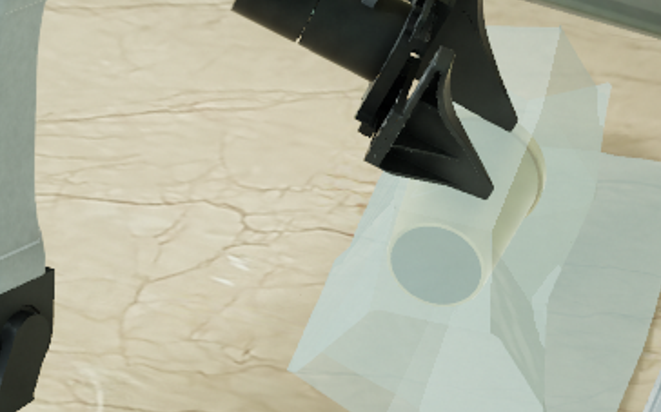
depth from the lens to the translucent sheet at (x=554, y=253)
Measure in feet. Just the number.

7.9

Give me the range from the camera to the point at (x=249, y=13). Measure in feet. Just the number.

7.6

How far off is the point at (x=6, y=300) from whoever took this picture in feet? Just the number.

7.0

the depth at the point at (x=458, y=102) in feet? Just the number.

7.9

